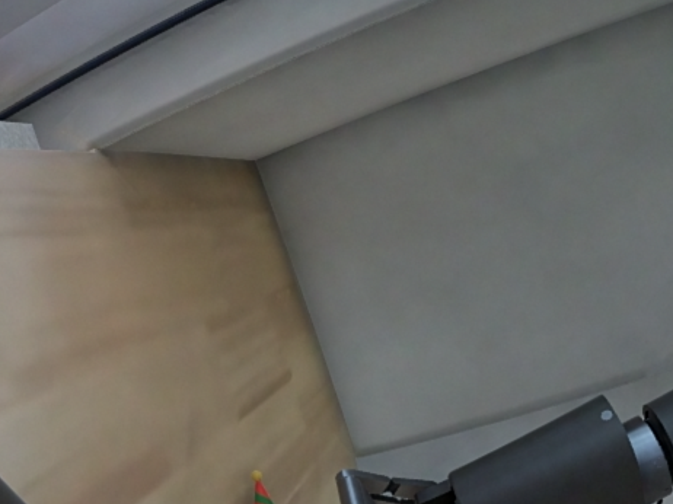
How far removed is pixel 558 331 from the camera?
70.0 centimetres

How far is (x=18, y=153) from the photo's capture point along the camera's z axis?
1.240ft

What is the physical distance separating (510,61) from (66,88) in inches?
16.47

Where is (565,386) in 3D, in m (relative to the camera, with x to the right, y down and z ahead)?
(0.227, 0.126, 0.702)

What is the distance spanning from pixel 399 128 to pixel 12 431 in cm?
50.6

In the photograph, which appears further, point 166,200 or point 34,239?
point 166,200

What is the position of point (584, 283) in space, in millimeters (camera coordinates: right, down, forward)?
(239, 27, 690)

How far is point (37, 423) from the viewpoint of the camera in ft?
1.057

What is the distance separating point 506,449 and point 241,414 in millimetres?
258

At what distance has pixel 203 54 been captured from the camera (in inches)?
17.29

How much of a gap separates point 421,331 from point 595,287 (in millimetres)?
176

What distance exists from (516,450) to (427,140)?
44.1 cm

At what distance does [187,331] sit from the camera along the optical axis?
1.629ft

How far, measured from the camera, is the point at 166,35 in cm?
44.4

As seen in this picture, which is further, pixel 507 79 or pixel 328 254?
pixel 328 254

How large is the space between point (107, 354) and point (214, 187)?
260 mm

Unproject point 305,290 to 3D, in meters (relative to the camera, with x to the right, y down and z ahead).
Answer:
(-0.032, 0.039, 0.757)

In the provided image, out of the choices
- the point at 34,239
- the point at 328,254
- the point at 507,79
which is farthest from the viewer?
the point at 328,254

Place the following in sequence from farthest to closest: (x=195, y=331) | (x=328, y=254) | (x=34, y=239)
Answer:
(x=328, y=254) → (x=195, y=331) → (x=34, y=239)

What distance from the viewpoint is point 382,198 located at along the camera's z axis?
0.730 m

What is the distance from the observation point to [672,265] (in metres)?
0.669

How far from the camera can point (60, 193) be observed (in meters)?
0.405
